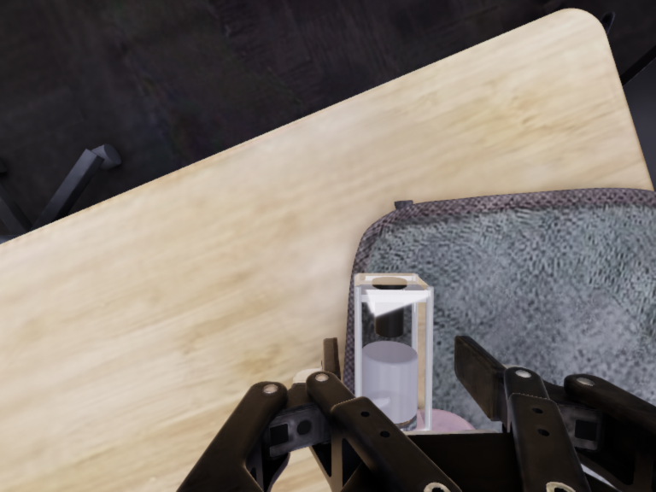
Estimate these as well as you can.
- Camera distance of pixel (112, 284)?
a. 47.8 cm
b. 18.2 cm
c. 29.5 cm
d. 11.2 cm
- b
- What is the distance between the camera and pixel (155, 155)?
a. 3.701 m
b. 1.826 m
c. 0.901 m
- c
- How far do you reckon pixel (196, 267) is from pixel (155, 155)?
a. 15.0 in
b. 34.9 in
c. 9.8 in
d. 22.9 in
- b
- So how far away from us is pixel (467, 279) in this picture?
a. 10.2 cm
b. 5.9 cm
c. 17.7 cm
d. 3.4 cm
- c
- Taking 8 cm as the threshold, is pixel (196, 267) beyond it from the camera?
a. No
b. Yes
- b
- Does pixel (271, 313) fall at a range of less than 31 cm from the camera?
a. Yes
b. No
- a
